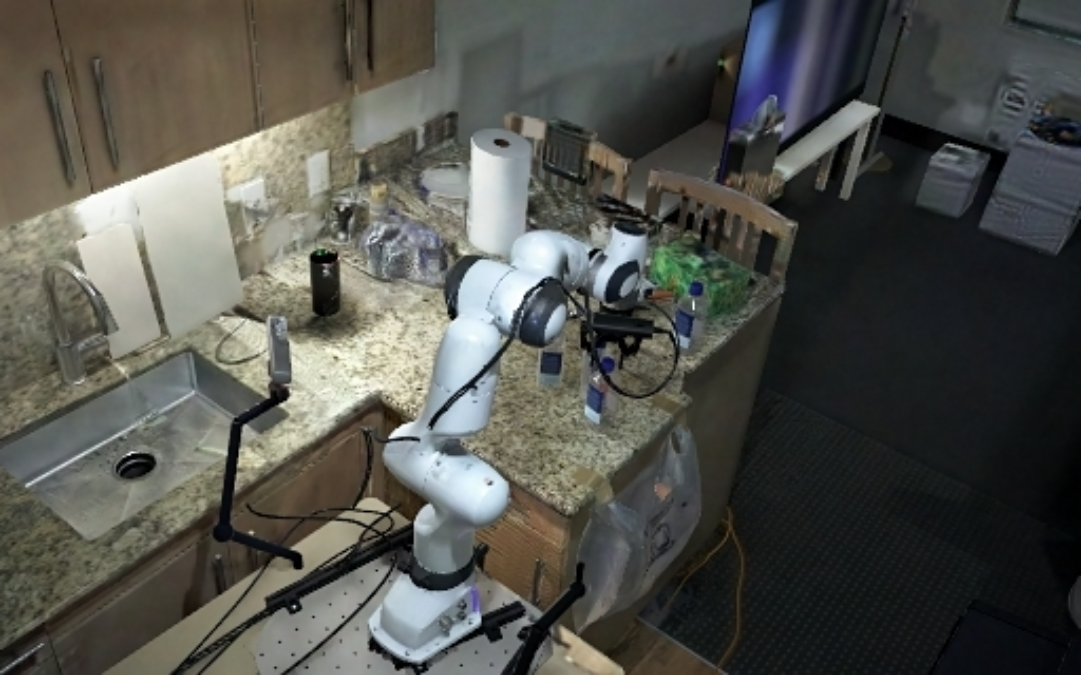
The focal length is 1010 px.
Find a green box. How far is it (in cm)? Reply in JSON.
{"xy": [680, 262], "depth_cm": 257.0}
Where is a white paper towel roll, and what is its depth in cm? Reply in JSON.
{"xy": [490, 155], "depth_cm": 255.0}
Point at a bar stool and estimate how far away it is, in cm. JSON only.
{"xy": [695, 186], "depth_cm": 294.8}
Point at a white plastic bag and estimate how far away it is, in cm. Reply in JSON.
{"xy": [628, 555], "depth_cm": 225.5}
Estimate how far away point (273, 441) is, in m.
2.232
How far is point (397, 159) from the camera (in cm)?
303.6
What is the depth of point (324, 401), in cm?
235.2
